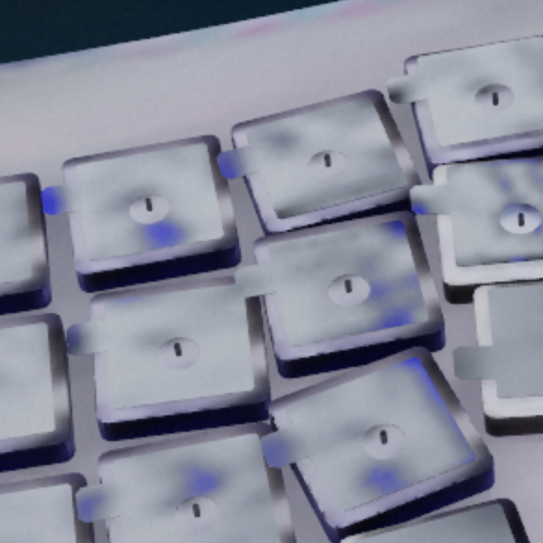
Measured from the camera, the spot at pixel (369, 308) is 12 in away.
Measured from the camera, the spot at pixel (321, 310) is 12 in away.
Measured from the camera, the spot at pixel (80, 23) is 16 in away.
Measured from the camera, the spot at pixel (293, 304) is 12 in away.
Measured from the camera, the spot at pixel (119, 234) is 12 in away.
Measured from the camera, the spot at pixel (482, 43) is 13 in away.
As the crow flies, the spot at pixel (482, 43) to the spot at pixel (321, 310) is 2 in.
